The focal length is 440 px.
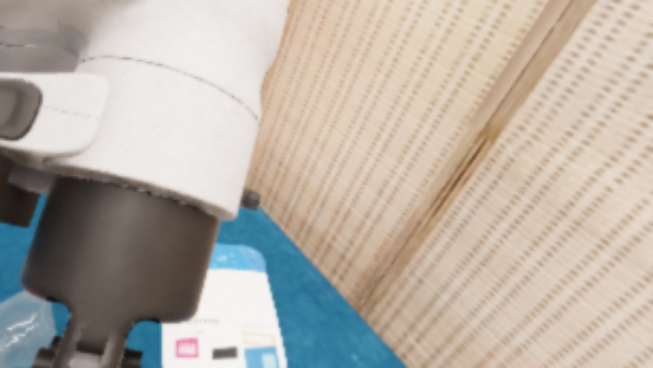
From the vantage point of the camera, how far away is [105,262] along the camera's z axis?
0.150 m

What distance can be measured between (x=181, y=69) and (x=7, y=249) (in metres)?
0.403

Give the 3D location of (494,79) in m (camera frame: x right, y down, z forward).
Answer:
(0.231, -0.151, 0.660)

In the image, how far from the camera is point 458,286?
0.749 metres

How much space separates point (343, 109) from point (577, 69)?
370mm

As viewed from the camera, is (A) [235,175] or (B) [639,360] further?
(B) [639,360]

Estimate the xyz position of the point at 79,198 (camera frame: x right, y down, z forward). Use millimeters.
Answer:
(-95, 5, 154)

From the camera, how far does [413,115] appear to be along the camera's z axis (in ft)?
2.447

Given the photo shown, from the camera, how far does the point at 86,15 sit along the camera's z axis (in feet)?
0.532

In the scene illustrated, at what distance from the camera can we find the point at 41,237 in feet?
0.511

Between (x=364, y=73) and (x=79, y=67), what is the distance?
0.653 meters

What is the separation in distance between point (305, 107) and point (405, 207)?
283 millimetres

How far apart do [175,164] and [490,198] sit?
0.610 meters

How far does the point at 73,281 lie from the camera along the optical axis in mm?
146

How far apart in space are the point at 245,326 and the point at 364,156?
17.11 inches

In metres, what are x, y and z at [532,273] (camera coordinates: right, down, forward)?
(0.285, 0.127, 0.669)

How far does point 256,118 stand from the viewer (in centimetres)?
20.0

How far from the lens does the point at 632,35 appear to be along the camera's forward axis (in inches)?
21.84

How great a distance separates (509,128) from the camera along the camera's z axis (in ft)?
2.163
